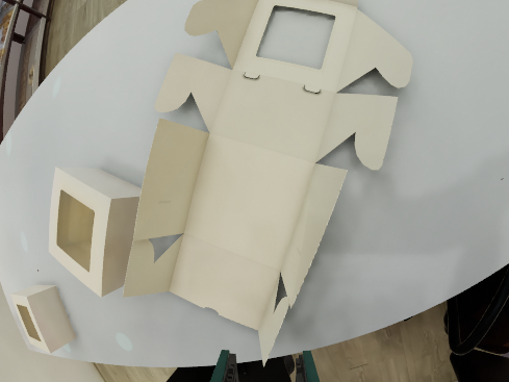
The gripper-frame vertical offset from the gripper line to the unfolded cream box at (260, 187) comes out to 0.077 m up.
The distance between the lens and the unfolded cream box at (260, 187) is 0.262 m.
The sideways correction needed to align the end effector with the unfolded cream box at (260, 187) is 0.009 m to the left.
From the end effector fingertips to the point at (191, 223) it is 0.203 m.
To aim directly at the point at (314, 172), the end effector must shift, in its own camera frame, up.
